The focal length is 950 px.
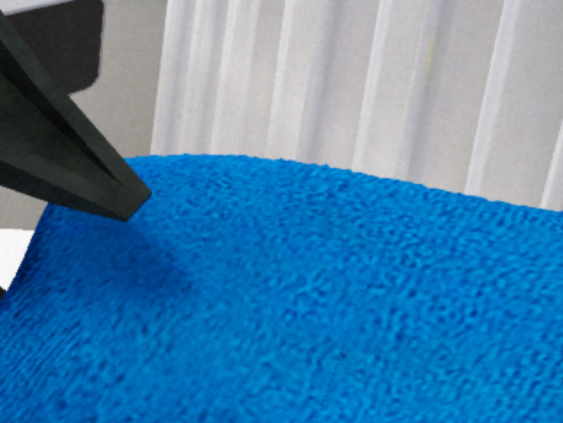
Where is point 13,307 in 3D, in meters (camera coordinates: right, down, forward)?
(-0.071, 0.026, 0.255)

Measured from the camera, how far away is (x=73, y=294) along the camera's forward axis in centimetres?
25.3

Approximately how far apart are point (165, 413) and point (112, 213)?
4.7cm

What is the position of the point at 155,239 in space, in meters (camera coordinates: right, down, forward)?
(-0.034, 0.008, 0.255)

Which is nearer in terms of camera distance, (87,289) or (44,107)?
(44,107)

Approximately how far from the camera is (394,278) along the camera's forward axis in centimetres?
23.3

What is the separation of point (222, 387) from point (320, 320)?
0.029m

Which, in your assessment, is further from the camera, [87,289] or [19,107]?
[87,289]

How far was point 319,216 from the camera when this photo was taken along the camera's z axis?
0.810 ft

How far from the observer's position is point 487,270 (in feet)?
0.753

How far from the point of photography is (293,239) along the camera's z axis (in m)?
0.244

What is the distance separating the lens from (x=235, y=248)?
0.247m

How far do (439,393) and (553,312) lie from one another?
0.034m

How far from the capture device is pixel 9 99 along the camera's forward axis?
0.221 m

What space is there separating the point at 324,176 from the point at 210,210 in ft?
0.106

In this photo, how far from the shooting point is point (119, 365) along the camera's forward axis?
230 millimetres

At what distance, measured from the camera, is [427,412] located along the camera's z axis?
0.689 ft

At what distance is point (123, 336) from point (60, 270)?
3.5 centimetres

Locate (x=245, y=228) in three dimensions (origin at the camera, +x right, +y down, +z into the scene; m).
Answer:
(-0.009, 0.004, 0.249)

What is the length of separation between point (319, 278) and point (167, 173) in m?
0.058
